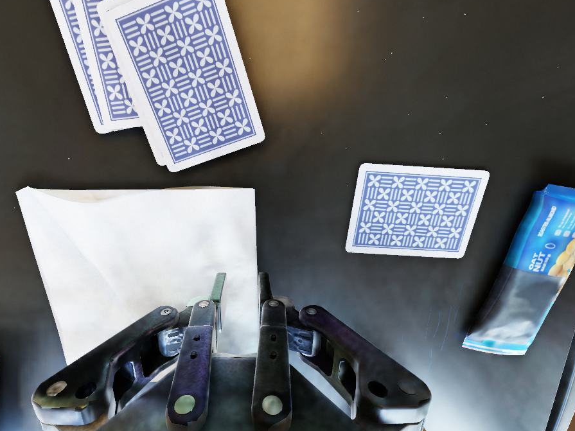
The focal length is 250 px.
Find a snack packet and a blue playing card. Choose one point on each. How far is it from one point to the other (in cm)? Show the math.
Snack packet: at (554, 232), depth: about 16.7 cm
Blue playing card: at (441, 227), depth: about 17.6 cm
Gap across the image: about 6.9 cm
Depth gap = 17.6 - 16.7 = 0.9 cm
Straight-line distance = sqrt(gap across the image^2 + depth gap^2) = sqrt(6.9^2 + 0.9^2) = 7.0 cm
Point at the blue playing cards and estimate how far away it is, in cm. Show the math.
Pixel: (198, 99)
Edges: (137, 95), (240, 52)
Span in the image = sqrt((240 - 137)^2 + (95 - 52)^2) = 112 px
Physical span: about 6.3 cm
Depth = focal length * physical span / span in the image = 250 * 6.3 / 112 = 14.1 cm
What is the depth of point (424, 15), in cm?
14.2
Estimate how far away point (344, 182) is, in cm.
16.9
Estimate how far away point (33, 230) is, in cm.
17.4
